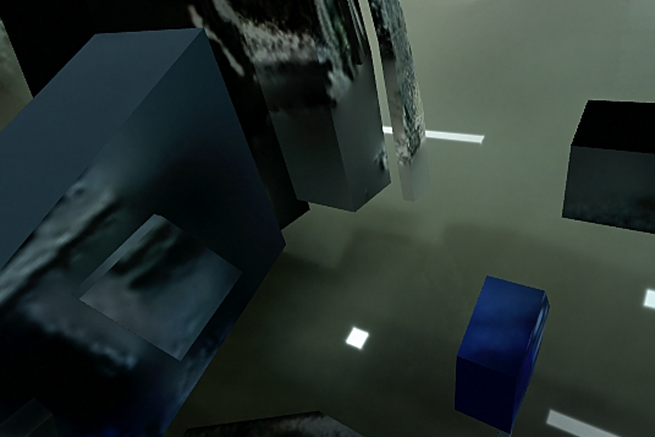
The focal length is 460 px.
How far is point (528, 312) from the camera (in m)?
0.463
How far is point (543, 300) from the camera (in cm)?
47.1
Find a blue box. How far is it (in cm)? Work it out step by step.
Pixel: (505, 367)
Endpoints: (474, 418), (524, 285)
Apparent span = sqrt((524 - 474)^2 + (418 - 285)^2) = 142 px
Physical span ≈ 15.1 cm
Depth = focal length * physical span / apparent span = 460 * 15.1 / 142 = 48.9 cm
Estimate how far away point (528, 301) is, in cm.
46.9
